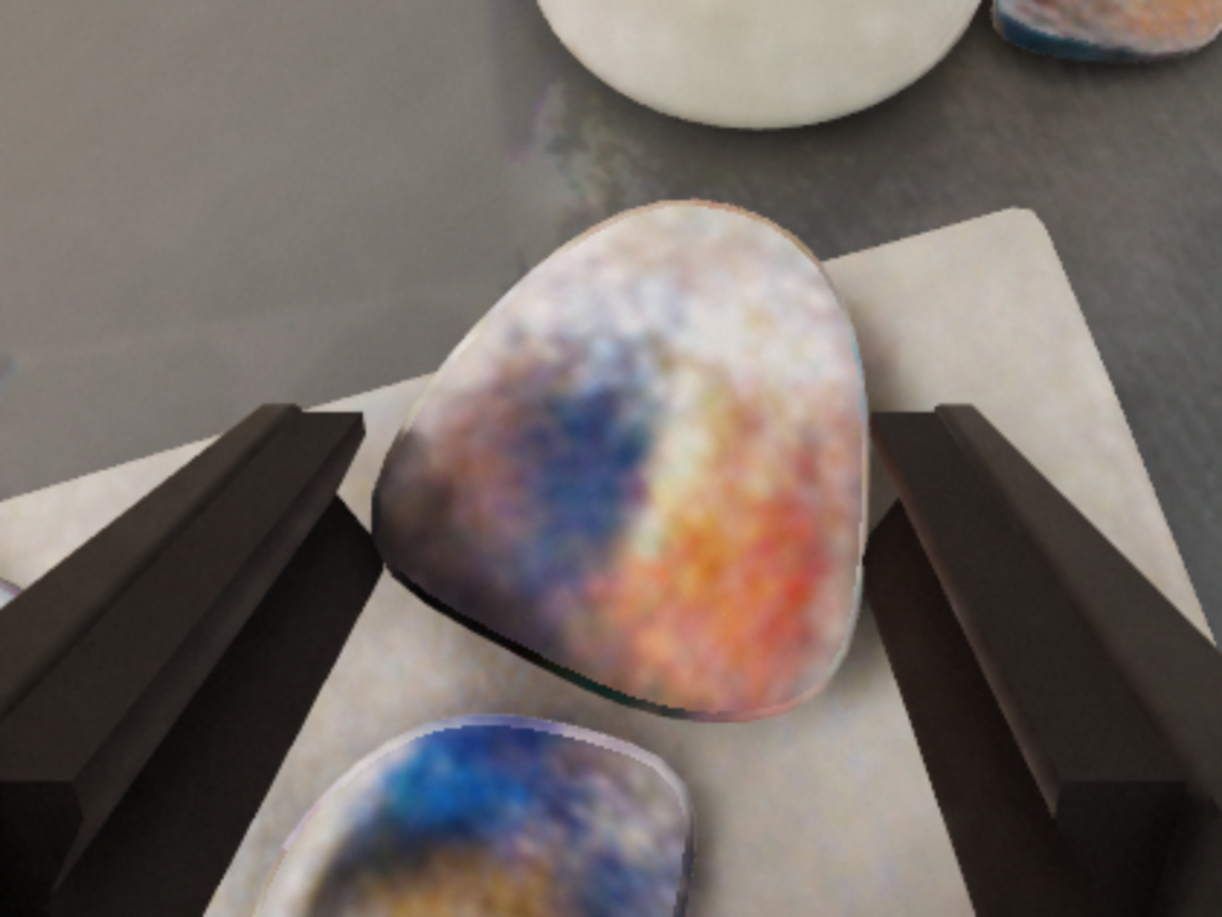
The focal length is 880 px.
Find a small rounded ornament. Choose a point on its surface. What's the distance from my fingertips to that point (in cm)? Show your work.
Where the fingertips would meet: pixel (621, 470), depth ≈ 11.2 cm
Small rounded ornament: pixel (552, 889), depth ≈ 12.3 cm
Forward = object depth - fingertip depth = 12.3 - 11.2 = 1.1 cm
Right of the fingertips ≈ -1.0 cm
Down from the fingertips ≈ 6.0 cm
Distance = √(forward² + right² + down²) = √(1.1² + (-1.0)² + 6.0²) = 6.2 cm
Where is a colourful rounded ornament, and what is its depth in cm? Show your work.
Position in the image: (706, 497)
Edge pixels: (556, 675), (780, 226)
Apparent size = √((780 - 556)² + (675 - 226)²) = 502 px
True size ≈ 6.1 cm
Distance = focal length × true size / apparent size = 880 × 6.1 / 502 = 10.7 cm
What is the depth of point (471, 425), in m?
0.109
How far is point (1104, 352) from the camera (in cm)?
21.9
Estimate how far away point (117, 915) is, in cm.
6.0
